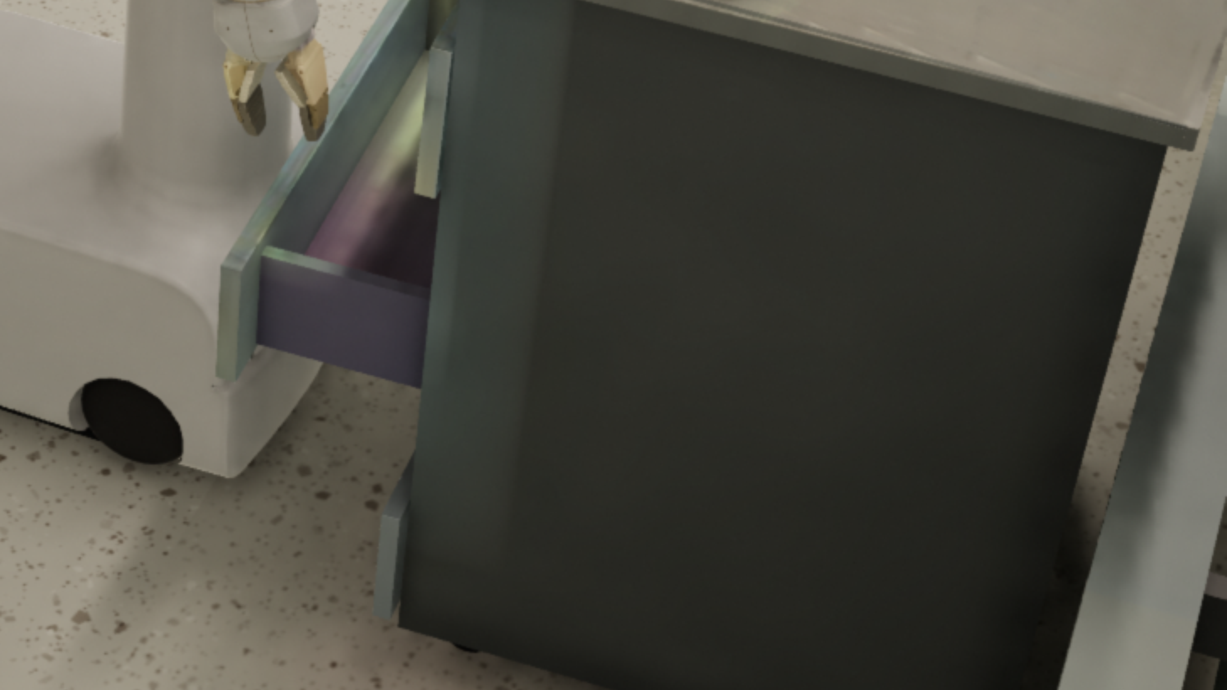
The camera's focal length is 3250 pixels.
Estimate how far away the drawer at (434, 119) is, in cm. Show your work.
Real span ≈ 16.4 cm
Opposite edges: (426, 196), (446, 18)
Span in pixels = √((446 - 426)² + (196 - 18)²) = 179 px
Distance from the camera = focal length · real span / span in pixels = 3250 · 16.4 / 179 = 297.8 cm
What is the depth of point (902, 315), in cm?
278.0
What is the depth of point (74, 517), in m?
3.387
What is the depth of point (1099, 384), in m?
2.754
